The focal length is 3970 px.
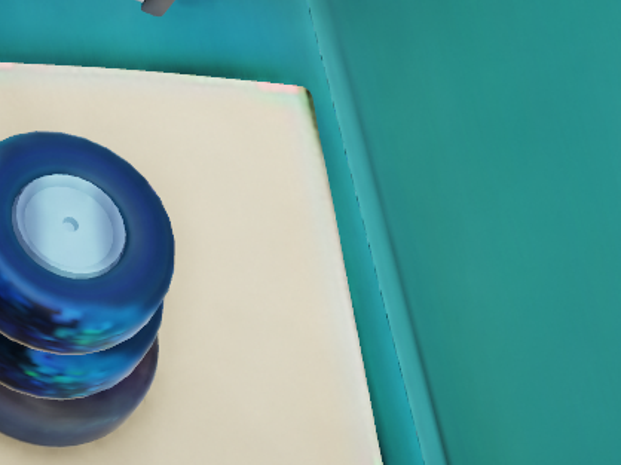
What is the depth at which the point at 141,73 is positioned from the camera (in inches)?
31.86

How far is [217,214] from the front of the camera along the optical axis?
79.9 centimetres

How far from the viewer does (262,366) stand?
78.4 cm

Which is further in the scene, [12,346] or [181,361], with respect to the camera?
[181,361]

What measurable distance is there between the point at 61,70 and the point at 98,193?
0.236 feet

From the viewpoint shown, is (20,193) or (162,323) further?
(162,323)

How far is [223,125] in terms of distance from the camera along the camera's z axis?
2.660 ft

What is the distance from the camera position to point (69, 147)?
2.419 ft

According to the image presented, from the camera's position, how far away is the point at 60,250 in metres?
0.73

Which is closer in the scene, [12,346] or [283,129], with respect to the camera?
[12,346]

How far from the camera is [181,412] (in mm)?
771

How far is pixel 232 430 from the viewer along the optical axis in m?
0.77

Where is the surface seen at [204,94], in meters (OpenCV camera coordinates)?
(-0.022, -0.028, 0.813)

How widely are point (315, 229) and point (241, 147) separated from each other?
2.3 cm

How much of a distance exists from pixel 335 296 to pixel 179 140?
0.04 metres

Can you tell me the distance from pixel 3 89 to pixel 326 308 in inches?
3.07

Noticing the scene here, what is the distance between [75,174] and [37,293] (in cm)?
2.9

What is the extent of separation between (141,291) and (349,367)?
0.08 metres

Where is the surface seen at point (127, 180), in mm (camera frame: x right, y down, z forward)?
(-34, -10, 739)

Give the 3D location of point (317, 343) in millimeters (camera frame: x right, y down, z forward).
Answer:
(1, 22, 792)

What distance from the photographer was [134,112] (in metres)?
0.80
